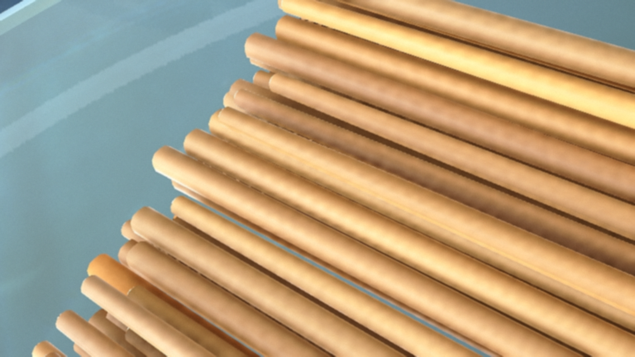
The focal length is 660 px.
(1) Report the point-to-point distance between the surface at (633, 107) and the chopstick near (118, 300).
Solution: About 4.6 inches.
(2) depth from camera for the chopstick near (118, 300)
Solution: About 5.9 inches.
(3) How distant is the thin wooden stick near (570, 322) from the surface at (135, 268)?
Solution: About 3.9 inches.
